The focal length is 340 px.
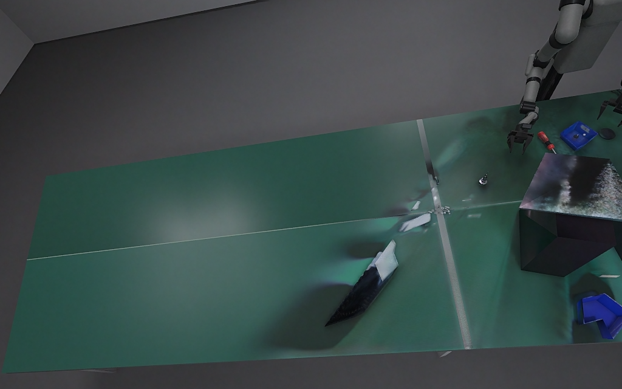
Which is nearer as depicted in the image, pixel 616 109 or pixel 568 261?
pixel 568 261

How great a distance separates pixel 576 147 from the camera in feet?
5.54

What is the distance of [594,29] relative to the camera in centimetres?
156.5

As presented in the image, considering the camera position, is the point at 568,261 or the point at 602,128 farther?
the point at 602,128

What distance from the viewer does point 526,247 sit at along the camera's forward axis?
1441 millimetres

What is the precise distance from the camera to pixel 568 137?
1.75 m

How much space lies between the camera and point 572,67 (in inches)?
68.47

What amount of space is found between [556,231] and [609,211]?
183 mm

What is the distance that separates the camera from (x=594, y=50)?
5.462ft

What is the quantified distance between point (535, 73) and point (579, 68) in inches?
8.92

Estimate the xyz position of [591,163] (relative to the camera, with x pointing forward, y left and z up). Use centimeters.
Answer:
(127.2, -103.7, 11.3)

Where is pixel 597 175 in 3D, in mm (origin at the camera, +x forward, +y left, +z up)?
(1245, -1036, 69)

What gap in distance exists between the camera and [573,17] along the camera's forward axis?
147.6cm

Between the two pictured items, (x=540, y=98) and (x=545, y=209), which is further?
(x=540, y=98)

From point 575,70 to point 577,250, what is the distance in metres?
1.07

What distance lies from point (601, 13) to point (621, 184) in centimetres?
79.1

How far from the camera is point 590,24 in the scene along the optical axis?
1512 millimetres
